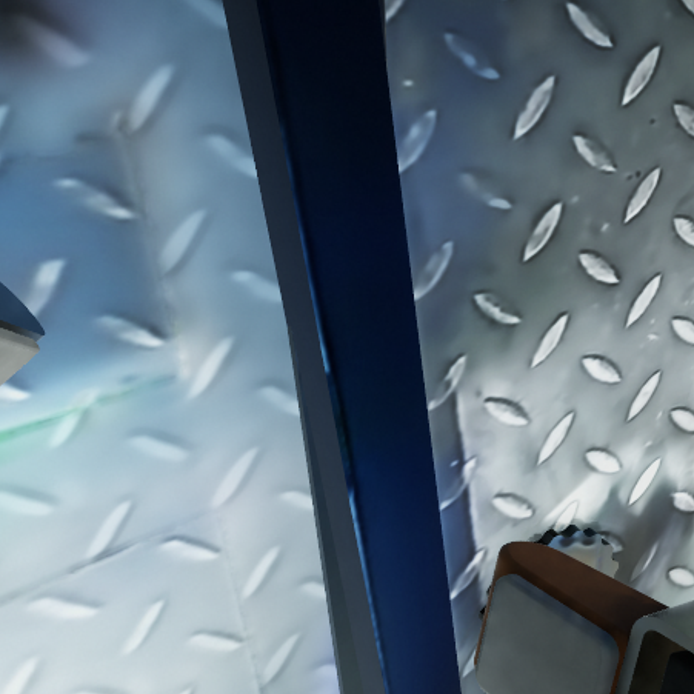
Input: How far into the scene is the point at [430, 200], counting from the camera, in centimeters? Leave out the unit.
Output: 27.0
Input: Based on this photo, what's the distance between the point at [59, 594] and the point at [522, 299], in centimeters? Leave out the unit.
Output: 19.3
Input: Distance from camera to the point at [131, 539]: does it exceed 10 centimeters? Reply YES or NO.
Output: YES
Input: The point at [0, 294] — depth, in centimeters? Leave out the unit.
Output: 13.1
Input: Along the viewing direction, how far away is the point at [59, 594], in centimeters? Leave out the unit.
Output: 25.6
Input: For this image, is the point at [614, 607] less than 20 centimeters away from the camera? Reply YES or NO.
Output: YES
